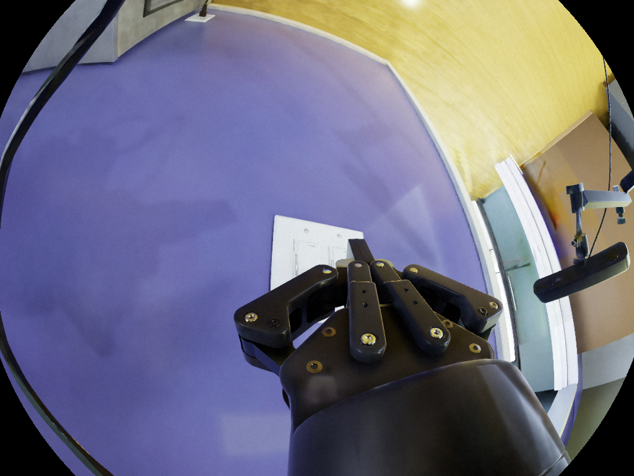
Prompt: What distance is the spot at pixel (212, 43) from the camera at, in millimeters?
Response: Around 433 millimeters

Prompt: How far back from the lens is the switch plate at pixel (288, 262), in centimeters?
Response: Around 26.0 centimeters

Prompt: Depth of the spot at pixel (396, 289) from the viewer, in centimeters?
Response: Around 9.5 centimeters

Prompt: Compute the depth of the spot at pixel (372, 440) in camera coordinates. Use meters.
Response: Around 0.029 meters

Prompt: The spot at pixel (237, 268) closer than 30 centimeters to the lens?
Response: Yes

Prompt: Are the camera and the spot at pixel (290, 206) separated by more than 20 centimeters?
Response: Yes

